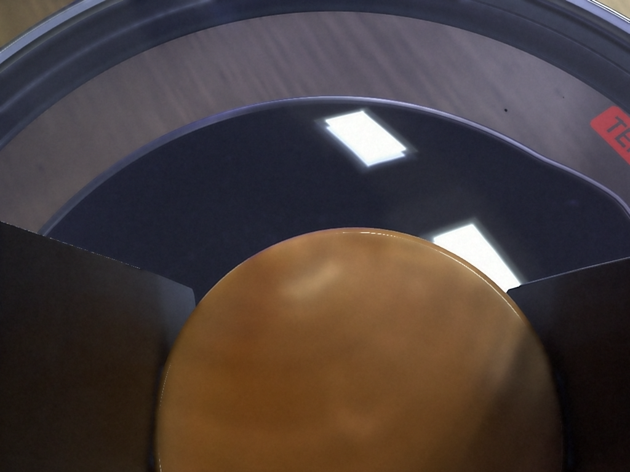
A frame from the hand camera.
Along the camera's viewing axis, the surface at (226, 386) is 63mm out.
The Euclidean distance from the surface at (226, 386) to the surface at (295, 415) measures 6mm.
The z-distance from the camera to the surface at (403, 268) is 65mm.
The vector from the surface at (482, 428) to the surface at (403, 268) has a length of 15mm.
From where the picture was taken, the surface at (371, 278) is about 65mm away.
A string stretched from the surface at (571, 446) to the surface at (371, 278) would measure 22mm.
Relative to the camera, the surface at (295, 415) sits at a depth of 62mm.
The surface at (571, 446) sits 61mm from the camera.
